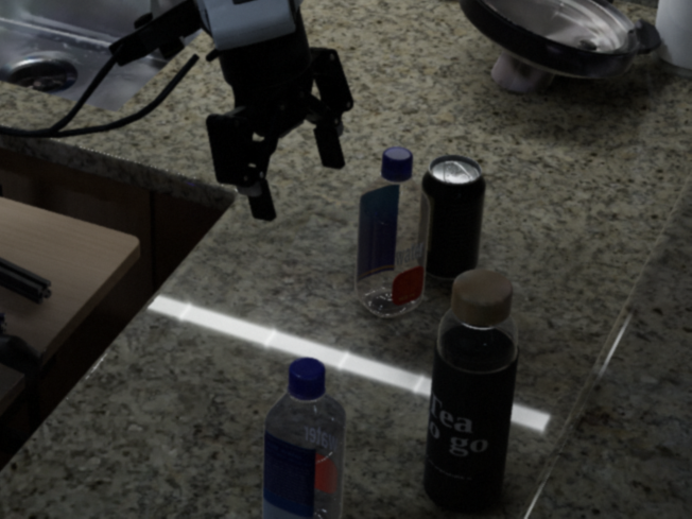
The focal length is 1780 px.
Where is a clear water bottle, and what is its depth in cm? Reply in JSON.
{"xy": [390, 227], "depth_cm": 173.6}
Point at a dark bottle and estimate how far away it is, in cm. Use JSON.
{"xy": [454, 484], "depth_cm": 155.7}
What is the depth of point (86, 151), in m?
2.060
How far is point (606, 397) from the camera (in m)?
1.535
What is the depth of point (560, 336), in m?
1.790
